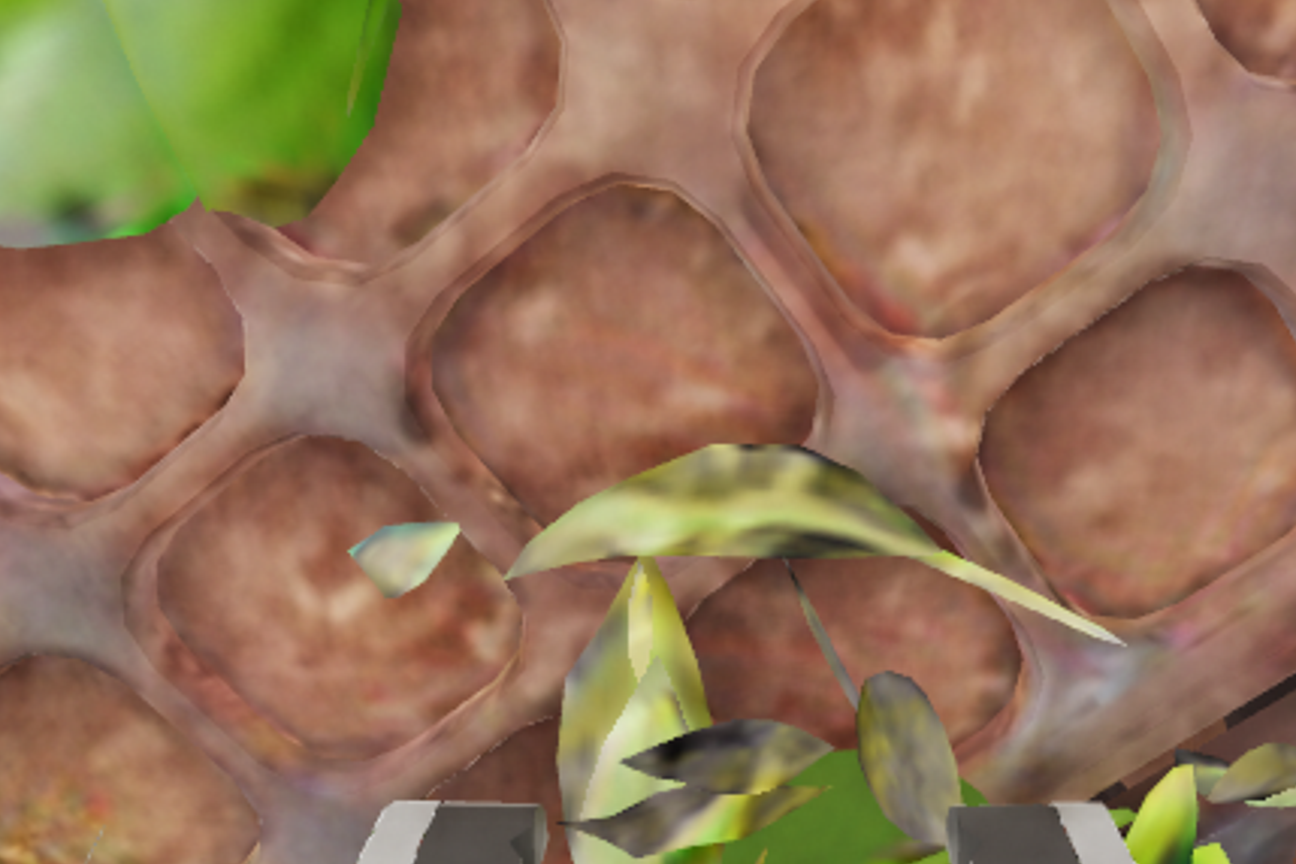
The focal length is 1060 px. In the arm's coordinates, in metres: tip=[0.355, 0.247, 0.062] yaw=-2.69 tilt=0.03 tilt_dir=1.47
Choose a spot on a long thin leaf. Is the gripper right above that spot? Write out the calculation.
Long thin leaf: pixel (771, 512)
Going straight down, the gripper lands at: (748, 776)
Error right in the image ≈ 0.003 m
Error up in the image ≈ 0.031 m
Image right, in the arm's axes = (cos(yaw), sin(yaw)) = (cos(-2.69), sin(-2.69)) = (-0.900, -0.436)
Image up, in the arm's axes = (-sin(yaw), cos(yaw)) = (0.436, -0.900)
Move = error right × image right + error up × image up = 0.003 × (-0.900, -0.436) + 0.031 × (0.436, -0.900) = (0.011, -0.029) m
New position = tip + move = (0.355, 0.247) + (0.011, -0.029) = (0.366, 0.218) m
Distance to move = √(0.011² + (-0.029)²) = 0.031 m
Lined up (within 0.02 m)? 0.031 ≥ 0.02, so no
